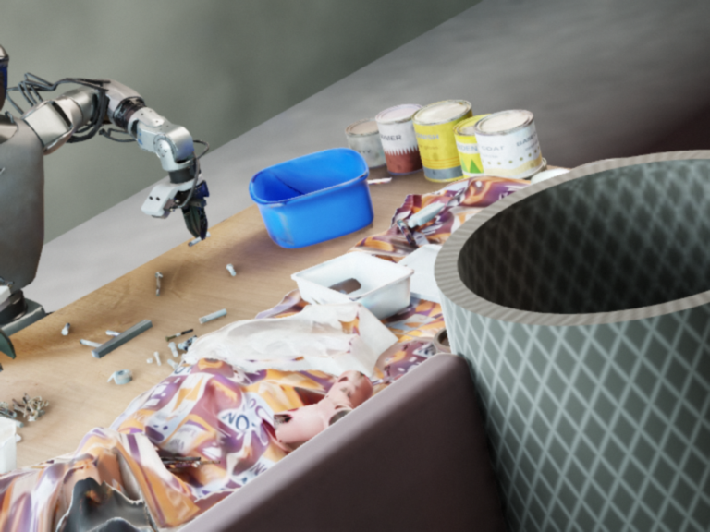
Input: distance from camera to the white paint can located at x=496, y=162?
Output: About 12.6 feet.
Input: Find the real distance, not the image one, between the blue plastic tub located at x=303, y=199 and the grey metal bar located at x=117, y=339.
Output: About 1.3 feet.
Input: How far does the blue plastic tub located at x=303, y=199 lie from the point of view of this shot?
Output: About 12.7 feet.
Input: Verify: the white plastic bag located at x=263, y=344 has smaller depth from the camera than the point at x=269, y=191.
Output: Yes.
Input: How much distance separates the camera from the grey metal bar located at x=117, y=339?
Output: About 12.2 feet.
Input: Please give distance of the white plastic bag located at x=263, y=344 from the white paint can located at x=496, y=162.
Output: About 2.0 feet.
